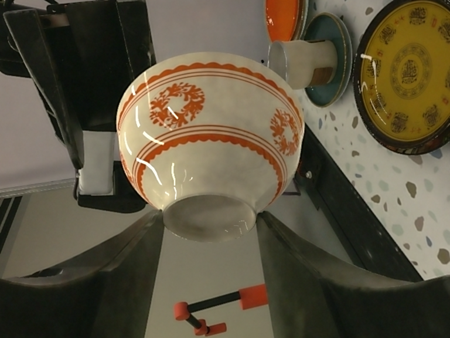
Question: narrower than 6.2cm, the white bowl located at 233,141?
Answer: Nope

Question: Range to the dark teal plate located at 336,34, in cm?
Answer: 42cm

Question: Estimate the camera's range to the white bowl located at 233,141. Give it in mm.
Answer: 131mm

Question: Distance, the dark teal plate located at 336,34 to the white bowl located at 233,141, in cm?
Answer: 38cm

